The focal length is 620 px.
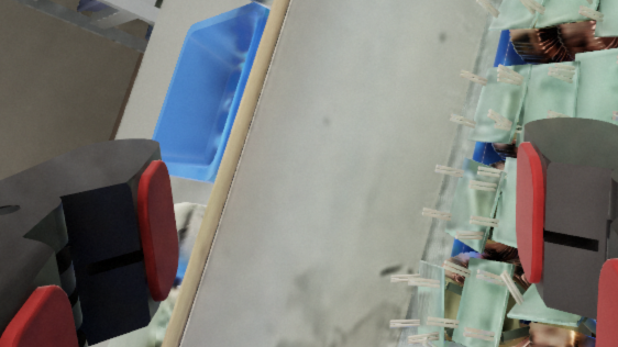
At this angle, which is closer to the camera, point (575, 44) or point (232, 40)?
point (575, 44)

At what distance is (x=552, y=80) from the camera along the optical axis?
0.234 metres

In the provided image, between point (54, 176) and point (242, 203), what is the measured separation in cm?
12.3

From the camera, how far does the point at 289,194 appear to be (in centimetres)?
28.8

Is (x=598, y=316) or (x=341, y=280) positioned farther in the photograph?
(x=341, y=280)

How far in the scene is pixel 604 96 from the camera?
21.6 cm

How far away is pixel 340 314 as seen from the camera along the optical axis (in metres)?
0.309

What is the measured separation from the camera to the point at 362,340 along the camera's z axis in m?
0.318

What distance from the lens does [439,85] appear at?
32.9 centimetres

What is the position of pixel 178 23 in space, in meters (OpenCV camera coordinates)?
(-0.171, -0.199, 0.832)

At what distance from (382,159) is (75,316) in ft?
0.656

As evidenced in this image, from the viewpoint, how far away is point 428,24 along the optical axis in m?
0.321

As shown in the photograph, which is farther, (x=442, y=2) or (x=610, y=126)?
(x=442, y=2)

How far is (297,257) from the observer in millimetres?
293

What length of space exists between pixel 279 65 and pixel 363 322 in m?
0.136

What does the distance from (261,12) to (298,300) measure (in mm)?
266

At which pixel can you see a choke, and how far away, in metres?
(501, 105), 0.254 metres

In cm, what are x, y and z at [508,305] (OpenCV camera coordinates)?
(7.5, 4.9, 22.9)
